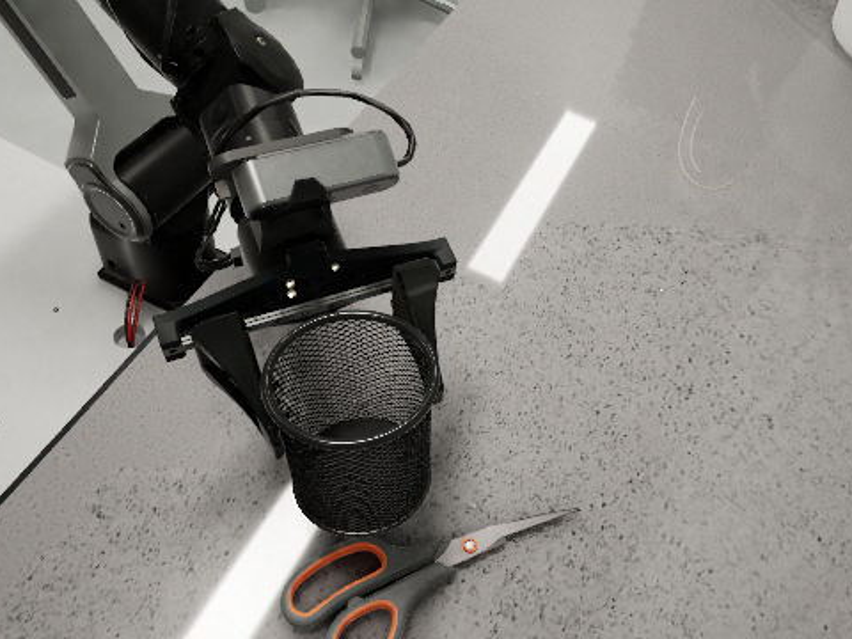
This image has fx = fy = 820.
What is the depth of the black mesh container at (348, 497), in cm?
46.4
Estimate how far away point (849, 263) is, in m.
0.75
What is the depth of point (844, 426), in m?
0.64
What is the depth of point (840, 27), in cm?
96.2
